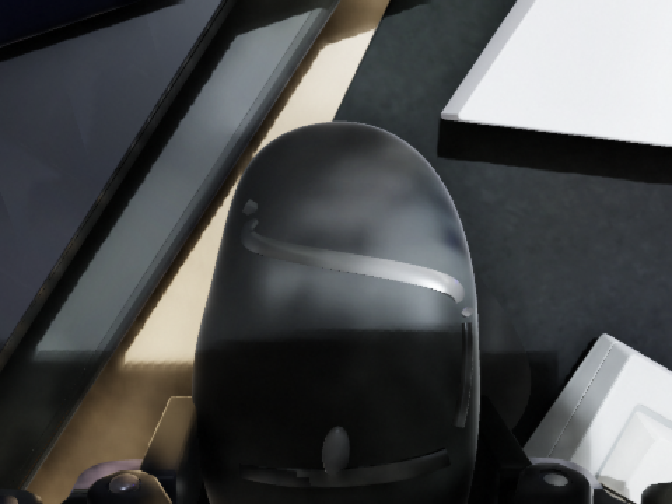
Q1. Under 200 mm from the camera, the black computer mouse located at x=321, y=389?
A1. Yes.

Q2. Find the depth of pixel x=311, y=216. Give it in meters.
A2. About 0.139 m.

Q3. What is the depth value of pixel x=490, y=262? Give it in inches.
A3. About 6.7 in.

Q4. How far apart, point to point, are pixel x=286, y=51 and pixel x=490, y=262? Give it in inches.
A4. About 2.7 in.

